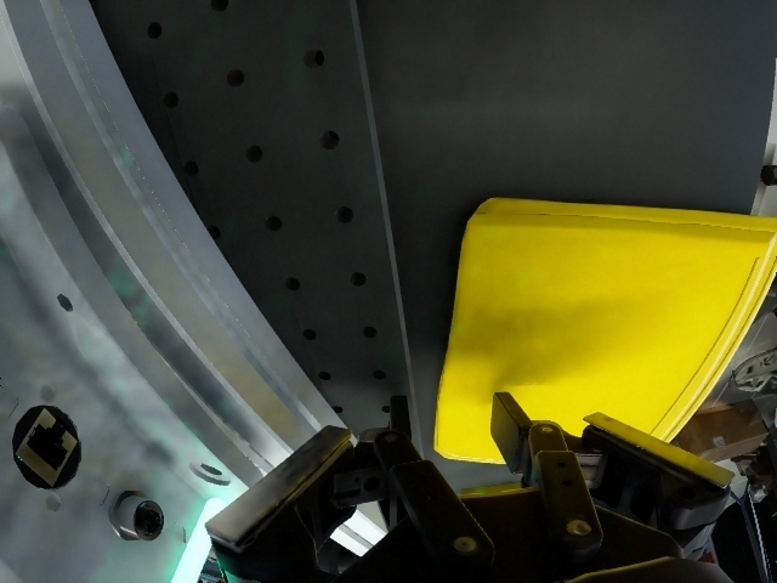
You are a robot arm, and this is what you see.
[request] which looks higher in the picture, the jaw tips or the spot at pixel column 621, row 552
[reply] The jaw tips are higher in the picture.
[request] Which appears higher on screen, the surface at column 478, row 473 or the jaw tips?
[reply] The jaw tips are higher in the frame.
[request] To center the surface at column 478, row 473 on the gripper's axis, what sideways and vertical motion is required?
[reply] Go 35 millimeters right and 81 millimeters down.
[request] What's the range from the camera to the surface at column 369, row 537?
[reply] I'd estimate 198 millimeters.
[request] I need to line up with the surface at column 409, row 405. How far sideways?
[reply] 18 millimeters left, roughly.
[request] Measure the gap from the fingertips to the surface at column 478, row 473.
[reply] 108 millimeters away.
